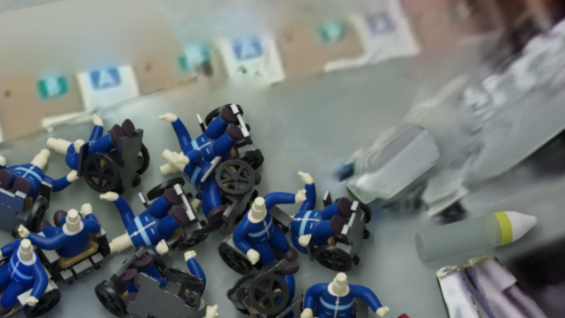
Pixel column 442, row 285 lies at roughly 1.4 m from the camera.
Looking through the camera, the bottle at column 385, row 164 is about 1.5 m away.
From the look of it, pixel column 125, row 311 is 1.4 m from the camera.
The doll at column 177, row 212 is at a depth of 1.4 m.
Taking depth into account, pixel column 442, row 285 and pixel column 289, row 253 are 0.1 m apart.
